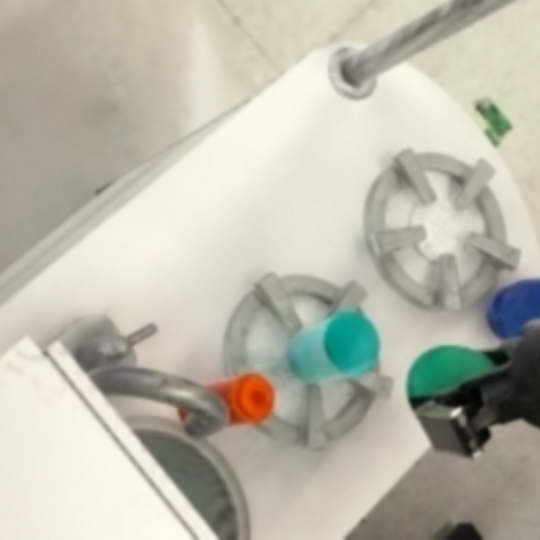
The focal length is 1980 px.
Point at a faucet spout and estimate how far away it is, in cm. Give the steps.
Pixel: (205, 418)
Edge pixels: (103, 367), (225, 425)
Span in pixels = sqrt((225 - 103)^2 + (425 - 367)^2) = 135 px
Real span: about 9.0 cm
Depth = focal length * real span / span in pixels = 1980 * 9.0 / 135 = 132.0 cm
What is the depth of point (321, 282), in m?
1.54
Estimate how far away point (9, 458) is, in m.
0.98
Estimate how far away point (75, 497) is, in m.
1.00
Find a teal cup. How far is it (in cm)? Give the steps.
Pixel: (327, 340)
Edge pixels: (319, 322), (345, 376)
Span in pixels = sqrt((345 - 319)^2 + (376 - 322)^2) = 60 px
Real span: about 4.4 cm
Depth = focal length * real span / span in pixels = 1980 * 4.4 / 60 = 145.2 cm
